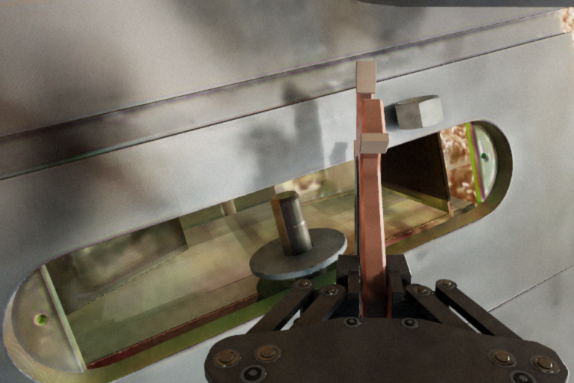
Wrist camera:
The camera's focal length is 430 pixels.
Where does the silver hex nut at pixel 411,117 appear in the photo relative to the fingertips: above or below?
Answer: Above
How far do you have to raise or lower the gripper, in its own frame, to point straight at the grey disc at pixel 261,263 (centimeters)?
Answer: 8.7cm down
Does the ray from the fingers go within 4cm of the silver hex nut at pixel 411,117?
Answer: No
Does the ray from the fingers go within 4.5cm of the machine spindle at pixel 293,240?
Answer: No
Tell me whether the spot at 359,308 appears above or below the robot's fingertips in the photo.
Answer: Below
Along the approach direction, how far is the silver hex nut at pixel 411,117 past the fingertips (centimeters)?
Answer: 15.0cm
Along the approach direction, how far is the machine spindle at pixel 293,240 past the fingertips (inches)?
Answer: 6.6in
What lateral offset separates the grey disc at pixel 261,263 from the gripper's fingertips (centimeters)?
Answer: 8.0cm left
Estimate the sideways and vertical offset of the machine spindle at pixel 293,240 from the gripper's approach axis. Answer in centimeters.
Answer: 5.3cm left; 6.8cm down
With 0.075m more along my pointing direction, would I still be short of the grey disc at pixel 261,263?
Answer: Yes
